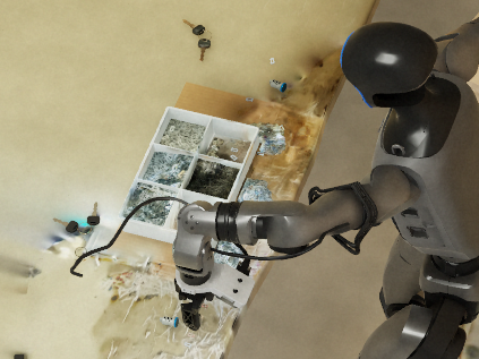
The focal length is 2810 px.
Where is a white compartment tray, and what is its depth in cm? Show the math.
Location: (232, 130)
Opposite edges: (145, 156), (237, 195)
Apparent size = √((237 - 145)² + (195 - 156)²) = 100 px
True size ≈ 16.7 cm
Distance from the camera = focal length × true size / apparent size = 2810 × 16.7 / 100 = 469.3 cm
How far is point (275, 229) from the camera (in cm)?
416.8
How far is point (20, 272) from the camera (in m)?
4.516
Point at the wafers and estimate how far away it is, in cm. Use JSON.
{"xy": [165, 176], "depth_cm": 456.1}
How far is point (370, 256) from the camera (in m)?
5.502
